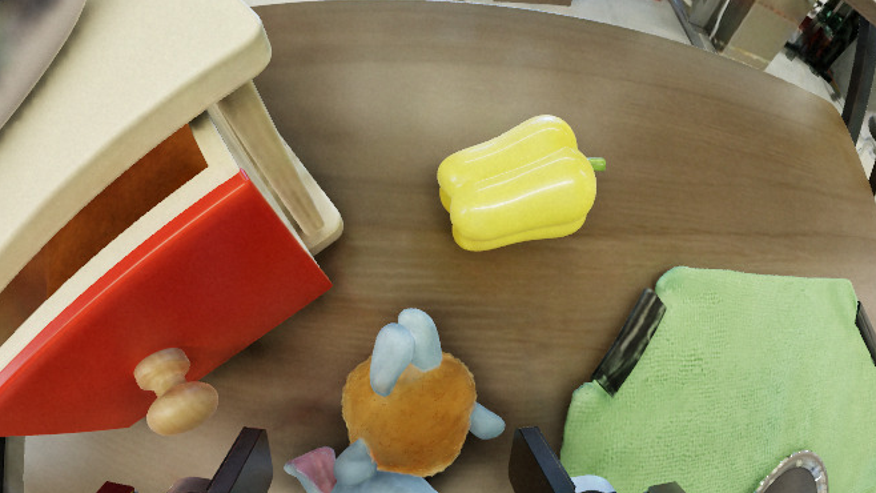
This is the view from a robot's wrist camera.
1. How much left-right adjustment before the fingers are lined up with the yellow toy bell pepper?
It's 2.2 in right.
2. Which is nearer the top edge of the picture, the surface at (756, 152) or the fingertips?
The surface at (756, 152) is closer to the top edge than the fingertips.
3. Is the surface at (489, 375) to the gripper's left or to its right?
Right, judging by the image.
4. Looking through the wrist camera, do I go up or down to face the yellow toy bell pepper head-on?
Nudge it up.
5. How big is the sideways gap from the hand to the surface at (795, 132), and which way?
Best guess: 12.3 in right.
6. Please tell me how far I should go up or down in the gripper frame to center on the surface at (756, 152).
Move 4.7 in up.
